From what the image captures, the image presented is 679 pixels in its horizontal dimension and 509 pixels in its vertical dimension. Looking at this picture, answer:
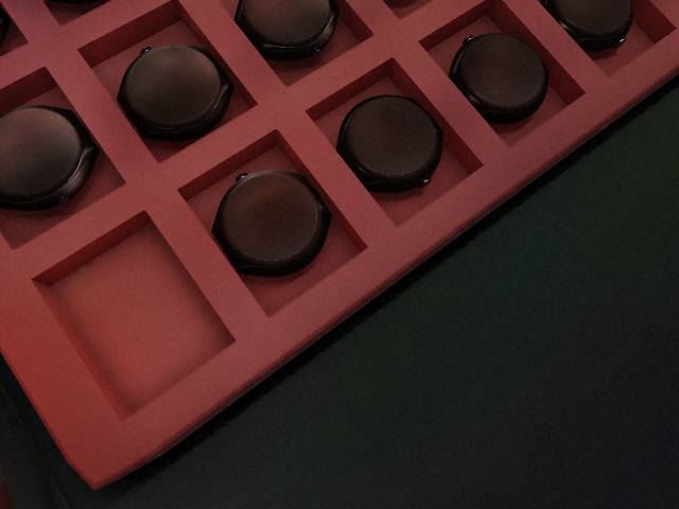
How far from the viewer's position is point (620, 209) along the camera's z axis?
0.270 metres

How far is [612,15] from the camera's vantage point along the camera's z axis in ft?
0.858

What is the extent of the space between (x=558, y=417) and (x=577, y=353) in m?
0.032

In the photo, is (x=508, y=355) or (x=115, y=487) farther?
(x=508, y=355)

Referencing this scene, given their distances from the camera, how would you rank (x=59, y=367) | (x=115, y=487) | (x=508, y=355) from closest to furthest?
(x=59, y=367) → (x=115, y=487) → (x=508, y=355)

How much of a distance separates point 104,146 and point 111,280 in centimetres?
5.6

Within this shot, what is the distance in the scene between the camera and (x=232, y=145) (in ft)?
0.739

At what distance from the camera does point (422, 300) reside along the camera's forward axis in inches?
9.77

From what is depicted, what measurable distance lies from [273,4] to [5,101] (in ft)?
0.416

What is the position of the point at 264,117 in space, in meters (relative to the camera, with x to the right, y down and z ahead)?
(-0.033, -0.061, 0.230)

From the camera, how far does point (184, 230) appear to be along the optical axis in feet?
0.702

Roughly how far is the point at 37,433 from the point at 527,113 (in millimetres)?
259

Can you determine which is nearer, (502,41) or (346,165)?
(346,165)

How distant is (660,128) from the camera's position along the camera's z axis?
284mm

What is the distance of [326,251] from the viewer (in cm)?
23.1

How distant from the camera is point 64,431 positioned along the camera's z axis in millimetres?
191

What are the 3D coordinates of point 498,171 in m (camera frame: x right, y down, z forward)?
(0.071, -0.037, 0.233)
